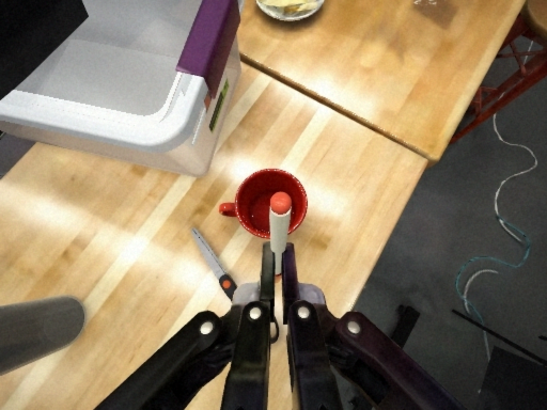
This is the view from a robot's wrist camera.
I'd like to know how much farther the grey water bottle at pixel (27, 325) is than the pen at pixel (280, 211) from where the camera is. Tell me briefly. -> Roughly 16.4 cm farther from the camera.
I'd like to know how much farther the point at (543, 71) is than the point at (191, 74) from where the camera is. Tell me briefly. -> Roughly 68.4 cm farther from the camera.
I'd like to know how much farther the white plate at pixel (277, 14) is than the scissors at pixel (227, 284) from where the camera is. Tell me briefly. -> Roughly 11.4 cm farther from the camera.
I'd like to know how much farther the point at (4, 201) is than the point at (194, 71) from where the camera is. Tell me briefly. -> Roughly 14.5 cm farther from the camera.
How far is the point at (342, 183) from where the picture was taken? Tell me briefly. -> 35.2 cm or so.
